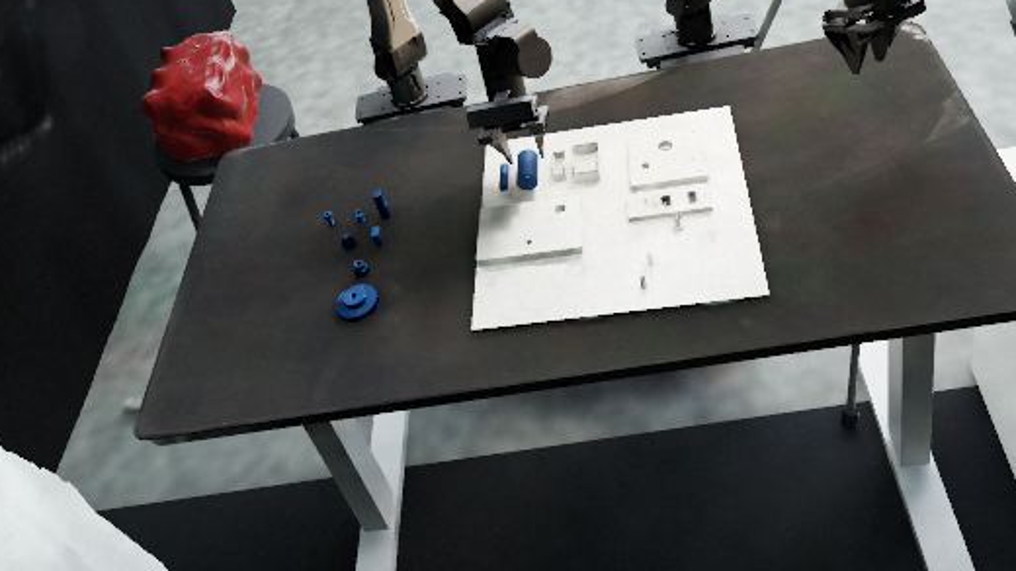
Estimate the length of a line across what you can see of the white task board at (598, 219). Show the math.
Real size ≈ 38.1 cm
Endpoints: (479, 234), (750, 201)
Size in the image = sqrt((750 - 479)^2 + (234 - 201)^2) = 273 px
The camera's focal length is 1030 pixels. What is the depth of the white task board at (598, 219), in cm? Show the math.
Depth = focal length * real size / size in the image = 1030 * 38.1 / 273 = 143.7 cm
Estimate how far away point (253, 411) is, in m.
1.349
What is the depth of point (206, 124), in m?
2.252
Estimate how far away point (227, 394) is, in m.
1.383
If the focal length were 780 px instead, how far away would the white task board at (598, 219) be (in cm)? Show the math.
Depth = focal length * real size / size in the image = 780 * 38.1 / 273 = 108.9 cm
